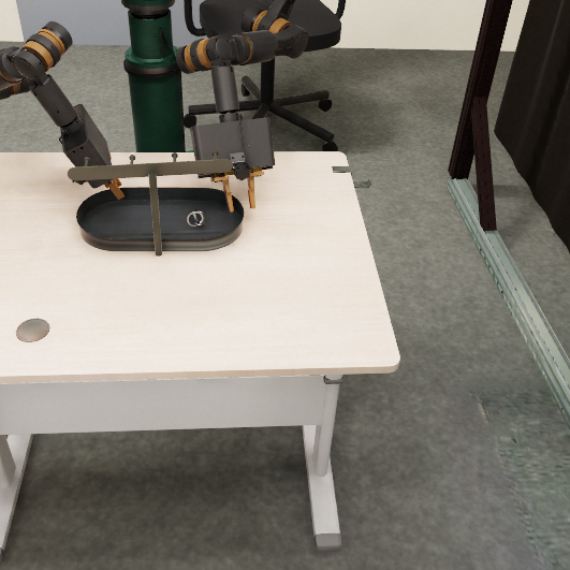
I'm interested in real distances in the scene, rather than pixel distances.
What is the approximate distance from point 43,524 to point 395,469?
787 millimetres

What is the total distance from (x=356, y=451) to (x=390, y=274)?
65.9cm

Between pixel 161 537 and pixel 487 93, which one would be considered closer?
pixel 161 537

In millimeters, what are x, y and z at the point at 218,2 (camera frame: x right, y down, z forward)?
(-251, -1063, 2511)

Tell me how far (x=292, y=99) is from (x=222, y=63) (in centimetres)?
158.7

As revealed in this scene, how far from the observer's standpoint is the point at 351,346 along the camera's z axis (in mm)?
1051

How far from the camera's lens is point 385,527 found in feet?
5.000

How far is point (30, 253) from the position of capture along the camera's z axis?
1175 millimetres

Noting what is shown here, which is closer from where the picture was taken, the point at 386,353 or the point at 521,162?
the point at 386,353

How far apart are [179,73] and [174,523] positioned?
1039 millimetres

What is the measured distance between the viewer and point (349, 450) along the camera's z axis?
1663mm

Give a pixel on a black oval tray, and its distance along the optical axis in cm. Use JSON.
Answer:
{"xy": [123, 230], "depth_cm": 123.1}

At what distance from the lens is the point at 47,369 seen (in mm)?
991

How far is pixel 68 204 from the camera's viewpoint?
4.214ft

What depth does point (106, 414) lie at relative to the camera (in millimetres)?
1380

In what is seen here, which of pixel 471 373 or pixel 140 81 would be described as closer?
pixel 140 81

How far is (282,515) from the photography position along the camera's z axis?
1533mm

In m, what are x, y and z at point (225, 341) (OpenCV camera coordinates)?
(-0.089, 0.085, 1.046)
